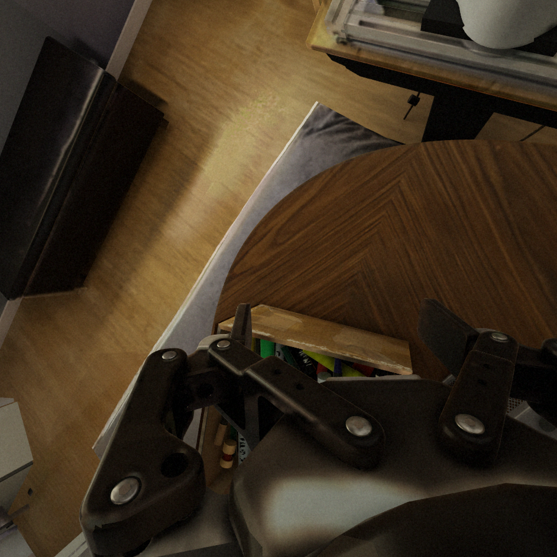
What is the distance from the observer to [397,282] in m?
0.364

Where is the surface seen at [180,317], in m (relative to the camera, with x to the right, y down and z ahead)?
(-0.375, 0.145, 1.135)

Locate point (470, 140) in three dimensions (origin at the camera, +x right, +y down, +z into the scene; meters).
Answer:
(0.212, -0.154, 0.333)

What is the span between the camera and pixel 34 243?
1.485 meters

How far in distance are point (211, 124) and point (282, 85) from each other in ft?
1.401

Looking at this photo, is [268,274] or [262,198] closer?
[268,274]

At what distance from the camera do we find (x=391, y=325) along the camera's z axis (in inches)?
14.51

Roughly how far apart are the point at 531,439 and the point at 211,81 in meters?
1.934

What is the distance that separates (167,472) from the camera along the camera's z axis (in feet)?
0.225

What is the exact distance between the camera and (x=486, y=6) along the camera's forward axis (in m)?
0.402

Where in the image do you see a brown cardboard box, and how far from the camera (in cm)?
(311, 328), 34.3 cm

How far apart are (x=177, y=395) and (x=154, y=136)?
1984 millimetres

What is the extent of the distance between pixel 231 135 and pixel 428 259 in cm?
148.7

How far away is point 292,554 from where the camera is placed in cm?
5.3

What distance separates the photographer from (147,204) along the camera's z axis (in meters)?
1.769

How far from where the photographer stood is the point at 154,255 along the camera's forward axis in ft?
5.787

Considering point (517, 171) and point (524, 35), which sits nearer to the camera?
point (517, 171)

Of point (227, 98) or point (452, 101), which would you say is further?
point (227, 98)
